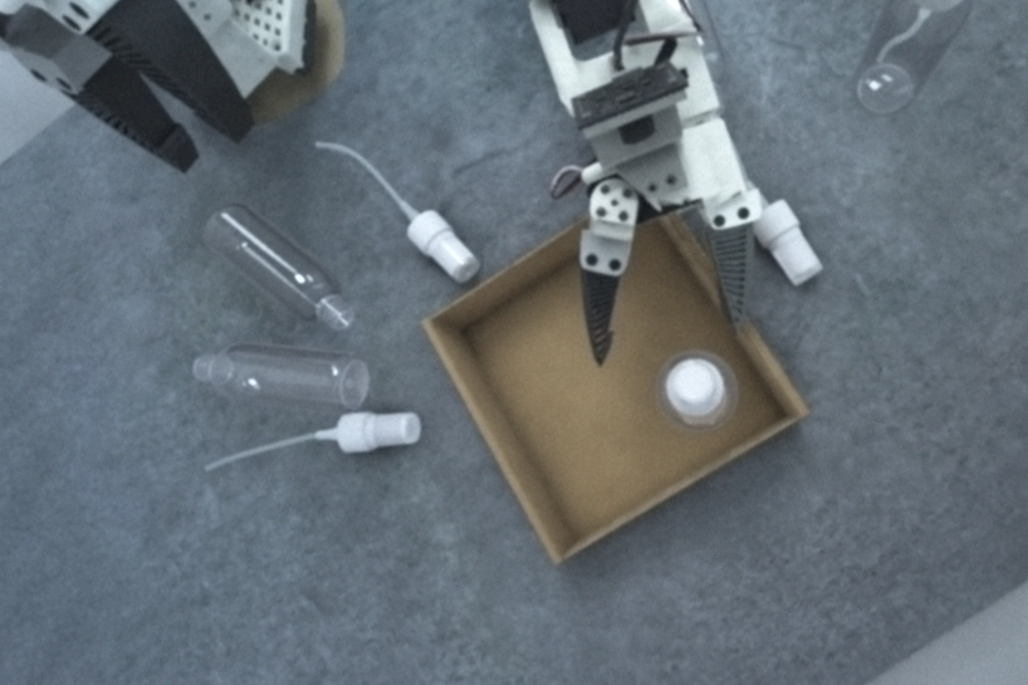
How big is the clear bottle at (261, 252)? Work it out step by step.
Real size ≈ 10.7 cm
Endpoints: (213, 213), (348, 324)
Size in pixels = sqrt((348 - 213)^2 + (324 - 213)^2) = 175 px
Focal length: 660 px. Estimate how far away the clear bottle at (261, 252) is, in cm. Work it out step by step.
Depth = focal length * real size / size in pixels = 660 * 10.7 / 175 = 40.4 cm
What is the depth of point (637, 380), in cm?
38.7
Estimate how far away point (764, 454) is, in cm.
37.2
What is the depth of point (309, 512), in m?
0.42
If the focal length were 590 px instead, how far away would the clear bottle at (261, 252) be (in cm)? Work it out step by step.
Depth = focal length * real size / size in pixels = 590 * 10.7 / 175 = 36.1 cm
